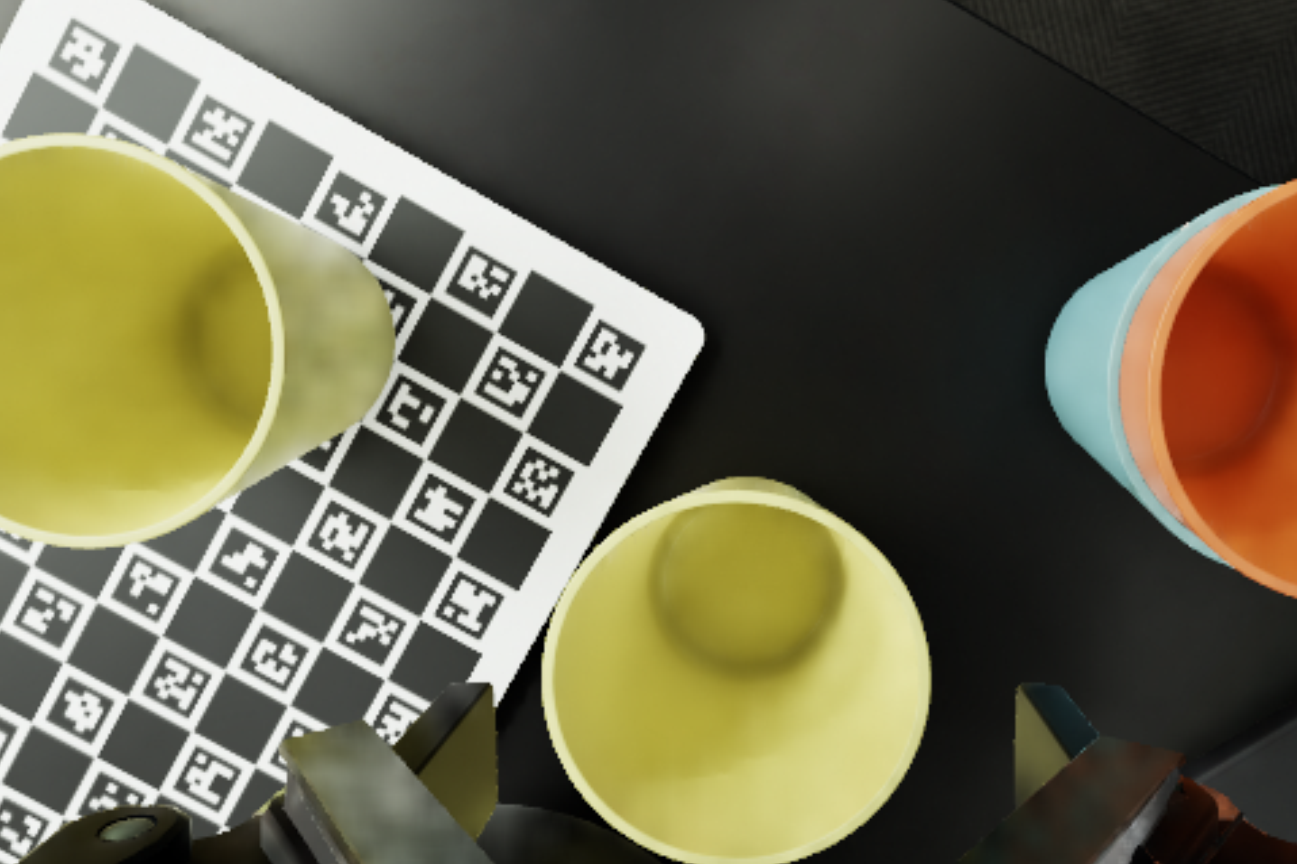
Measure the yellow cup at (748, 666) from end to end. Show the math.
True size ~ 7.7 cm
Opposite edges: (601, 814), (871, 544)
Size in the image = sqrt((871 - 601)**2 + (814 - 544)**2) = 382 px
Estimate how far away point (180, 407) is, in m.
0.247
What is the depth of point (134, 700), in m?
0.268
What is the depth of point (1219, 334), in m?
0.245
